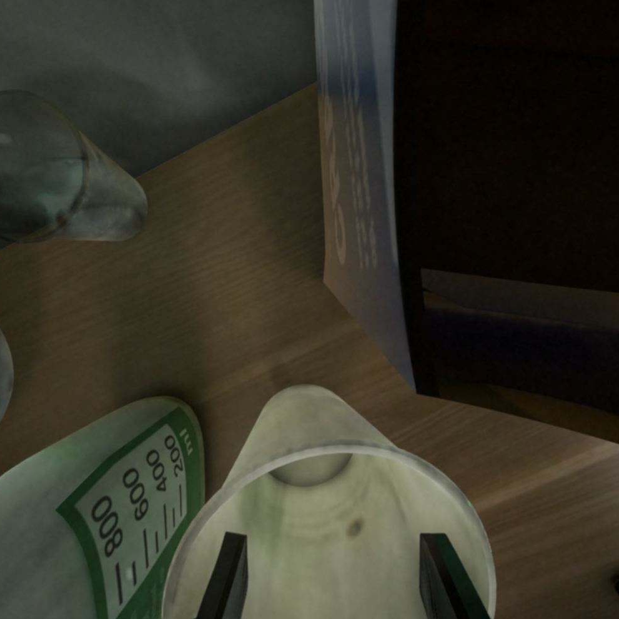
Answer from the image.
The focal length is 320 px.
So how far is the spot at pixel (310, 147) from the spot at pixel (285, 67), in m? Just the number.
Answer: 0.088
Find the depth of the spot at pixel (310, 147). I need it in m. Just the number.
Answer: 0.216
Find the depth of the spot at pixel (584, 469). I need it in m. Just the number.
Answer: 0.230
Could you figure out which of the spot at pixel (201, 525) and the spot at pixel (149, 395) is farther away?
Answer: spot at pixel (149, 395)
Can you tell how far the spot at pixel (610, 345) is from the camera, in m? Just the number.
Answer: 0.033
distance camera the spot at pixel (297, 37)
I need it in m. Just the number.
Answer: 0.226
